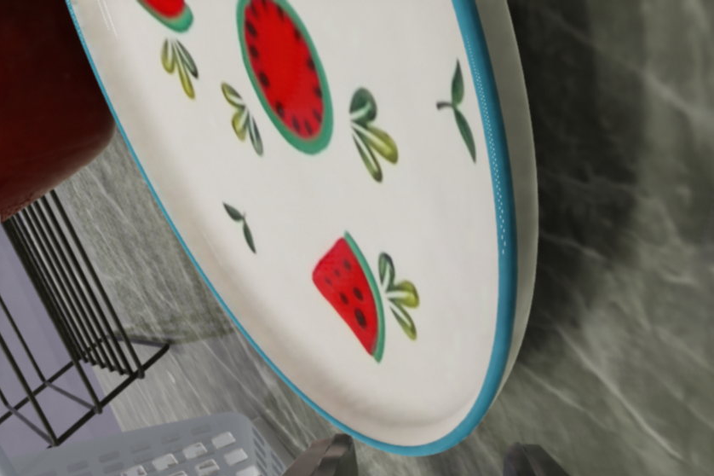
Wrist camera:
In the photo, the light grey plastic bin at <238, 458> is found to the left of the gripper.
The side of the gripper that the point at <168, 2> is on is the left.
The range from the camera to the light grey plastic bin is 47.3 cm.
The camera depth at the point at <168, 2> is 26.9 cm.
